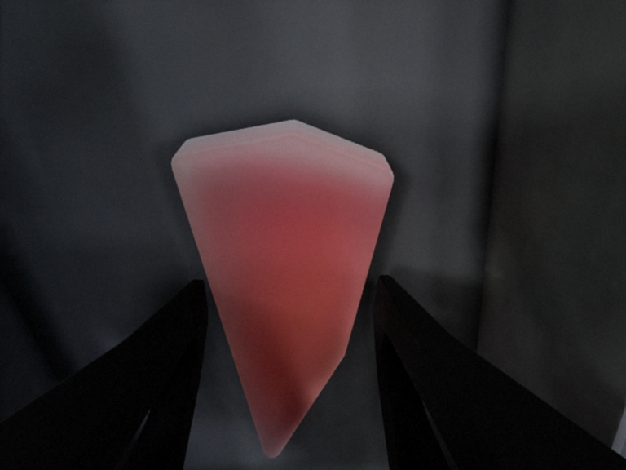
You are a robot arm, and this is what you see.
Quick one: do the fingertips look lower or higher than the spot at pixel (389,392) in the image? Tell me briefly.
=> In the image, the fingertips appear higher than the spot at pixel (389,392).
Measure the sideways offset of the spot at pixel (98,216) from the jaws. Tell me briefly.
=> 5.1 cm to the left or so.
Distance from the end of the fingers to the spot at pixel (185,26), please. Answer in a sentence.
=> The gap is 6.9 cm.
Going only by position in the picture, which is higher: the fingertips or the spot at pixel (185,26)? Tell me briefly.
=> In the picture, the spot at pixel (185,26) appears higher than the fingertips.
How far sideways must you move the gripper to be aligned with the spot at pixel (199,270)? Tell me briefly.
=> Probably 2.6 cm to the left.
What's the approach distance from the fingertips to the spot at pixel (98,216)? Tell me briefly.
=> 1.2 cm ahead.
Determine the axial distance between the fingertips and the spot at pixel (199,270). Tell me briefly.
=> Around 1.0 cm forward.
